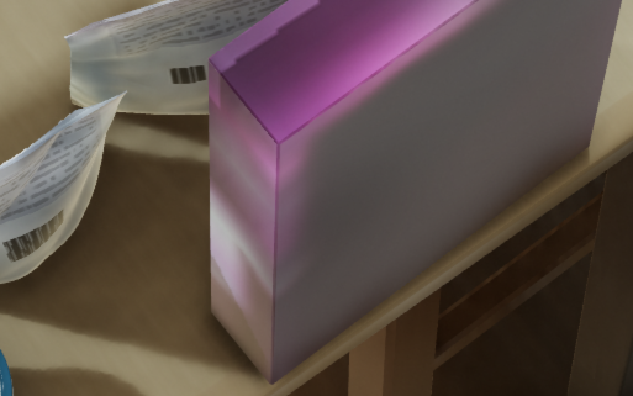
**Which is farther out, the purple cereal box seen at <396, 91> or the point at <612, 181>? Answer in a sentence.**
My answer is the point at <612, 181>.

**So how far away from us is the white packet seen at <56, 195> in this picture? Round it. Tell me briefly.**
Looks like 1.9 m.

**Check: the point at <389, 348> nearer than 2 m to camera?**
No

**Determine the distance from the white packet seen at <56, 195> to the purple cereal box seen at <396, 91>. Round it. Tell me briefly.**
Estimated: 0.2 m.

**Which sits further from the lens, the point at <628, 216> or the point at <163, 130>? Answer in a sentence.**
The point at <628, 216> is deeper.

